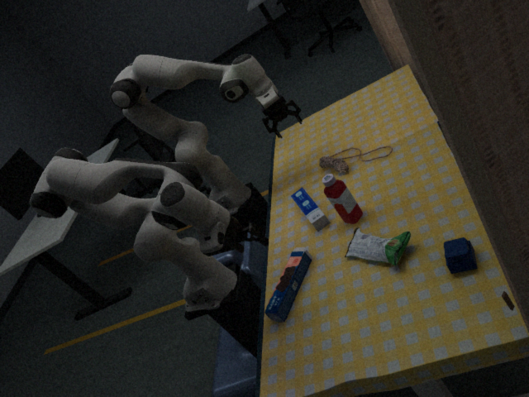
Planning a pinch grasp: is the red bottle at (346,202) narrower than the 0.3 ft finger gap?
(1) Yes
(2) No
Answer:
(1)
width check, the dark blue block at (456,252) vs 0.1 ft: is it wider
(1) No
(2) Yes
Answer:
(2)
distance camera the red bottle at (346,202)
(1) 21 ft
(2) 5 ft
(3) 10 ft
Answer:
(2)
